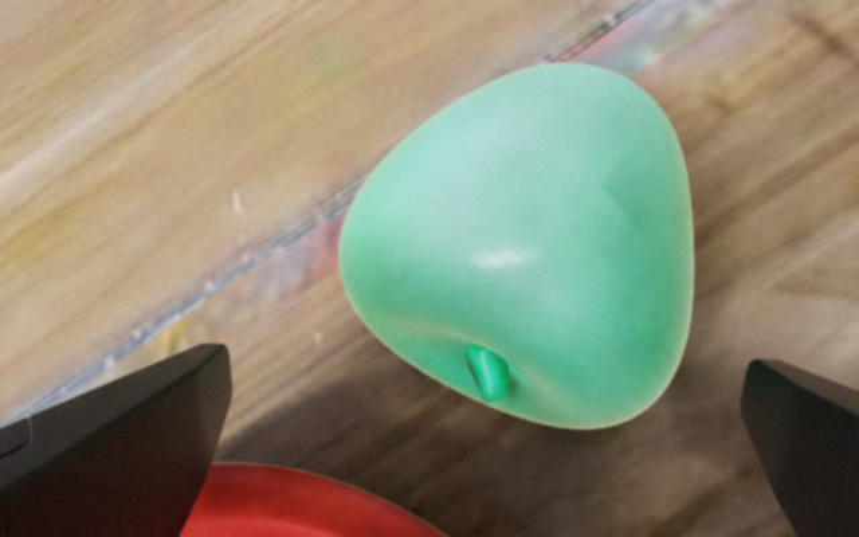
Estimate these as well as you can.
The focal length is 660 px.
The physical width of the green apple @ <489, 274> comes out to 6 cm.
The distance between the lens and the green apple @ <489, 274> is 10 cm.
